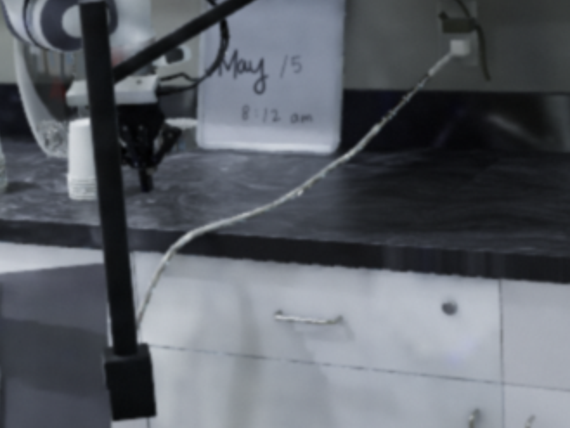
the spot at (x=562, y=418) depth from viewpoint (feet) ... 8.0
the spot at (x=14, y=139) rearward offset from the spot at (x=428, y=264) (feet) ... 3.0
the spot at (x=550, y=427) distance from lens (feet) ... 8.1
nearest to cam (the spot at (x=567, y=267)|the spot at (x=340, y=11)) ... spot at (x=567, y=267)
